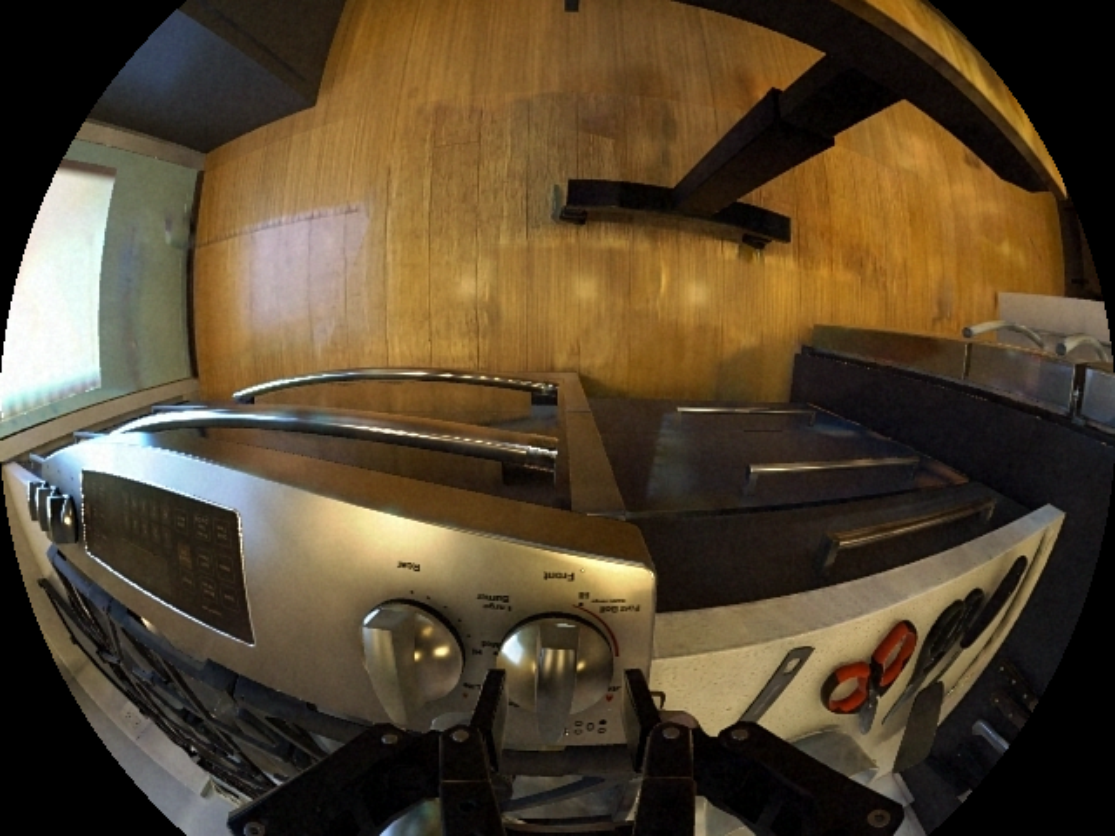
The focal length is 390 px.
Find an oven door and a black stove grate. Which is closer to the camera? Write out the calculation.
Oven door: pixel (537, 387), depth ~ 58.3 cm
Black stove grate: pixel (215, 678), depth ~ 15.0 cm
Comparison: 15.0 < 58.3
Answer: black stove grate
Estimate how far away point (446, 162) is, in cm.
89.4
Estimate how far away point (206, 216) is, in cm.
88.2
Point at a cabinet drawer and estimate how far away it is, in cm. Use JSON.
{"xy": [615, 410], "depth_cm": 82.7}
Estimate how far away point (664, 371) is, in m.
1.044
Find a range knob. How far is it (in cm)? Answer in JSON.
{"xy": [540, 676], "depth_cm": 12.2}
